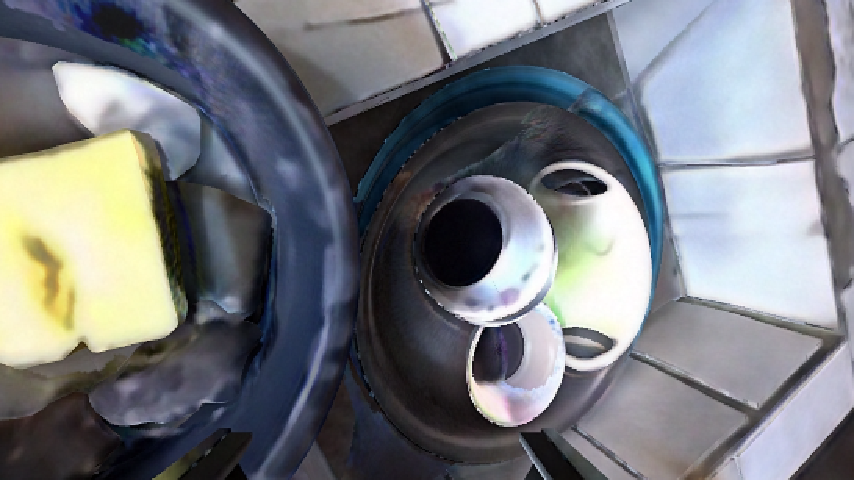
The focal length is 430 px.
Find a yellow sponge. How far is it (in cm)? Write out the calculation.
Position in the image: (60, 211)
Edge pixels: (46, 150), (92, 351)
Size in pixels = sqrt((92 - 46)**2 + (351 - 150)**2) = 206 px
Physical size ~ 8.3 cm
Depth = focal length * physical size / size in pixels = 430 * 8.3 / 206 = 17.3 cm
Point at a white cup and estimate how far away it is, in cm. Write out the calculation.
Position in the image: (502, 254)
Edge pixels: (483, 175), (483, 320)
Size in pixels = 320 - 175 = 145 px
Physical size ~ 15.1 cm
Depth = focal length * physical size / size in pixels = 430 * 15.1 / 145 = 44.8 cm
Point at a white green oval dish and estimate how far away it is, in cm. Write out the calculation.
Position in the image: (607, 235)
Edge pixels: (579, 161), (608, 364)
Size in pixels = sqrt((608 - 579)**2 + (364 - 161)**2) = 205 px
Physical size ~ 24.4 cm
Depth = focal length * physical size / size in pixels = 430 * 24.4 / 205 = 51.2 cm
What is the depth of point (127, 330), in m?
0.18
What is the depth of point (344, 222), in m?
0.18
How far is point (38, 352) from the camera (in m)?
0.18
